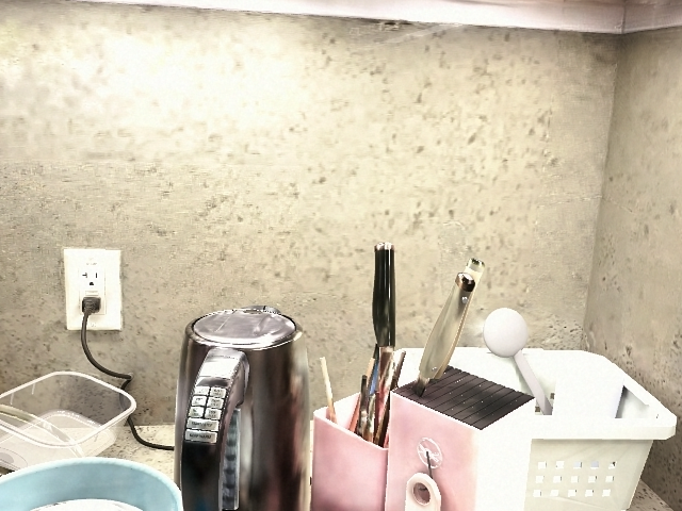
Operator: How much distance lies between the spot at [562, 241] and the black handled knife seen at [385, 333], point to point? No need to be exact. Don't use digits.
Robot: Forty-two centimetres.
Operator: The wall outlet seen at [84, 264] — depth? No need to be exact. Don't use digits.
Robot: Ninety-one centimetres.
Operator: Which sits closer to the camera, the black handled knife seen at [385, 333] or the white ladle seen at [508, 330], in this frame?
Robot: The black handled knife.
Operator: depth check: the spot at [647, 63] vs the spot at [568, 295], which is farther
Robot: The spot at [568, 295].
